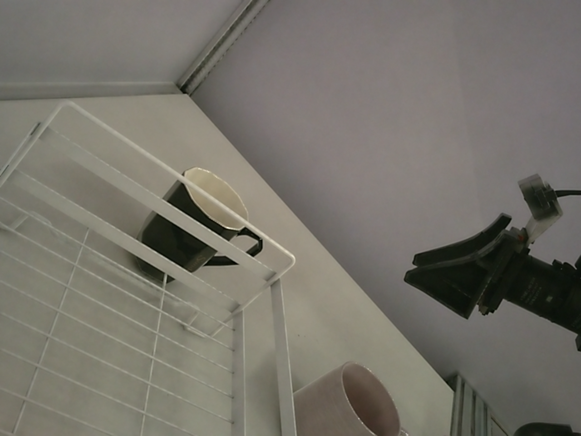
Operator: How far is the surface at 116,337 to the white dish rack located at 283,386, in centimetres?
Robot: About 16.4 centimetres
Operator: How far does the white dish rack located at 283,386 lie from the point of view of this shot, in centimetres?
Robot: About 45.1 centimetres
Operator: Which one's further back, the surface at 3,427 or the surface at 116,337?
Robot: The surface at 116,337
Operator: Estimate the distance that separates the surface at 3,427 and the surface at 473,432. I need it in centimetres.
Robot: About 75.6 centimetres
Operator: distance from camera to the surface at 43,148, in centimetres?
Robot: About 60.7 centimetres
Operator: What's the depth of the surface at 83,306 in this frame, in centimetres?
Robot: About 50.0 centimetres
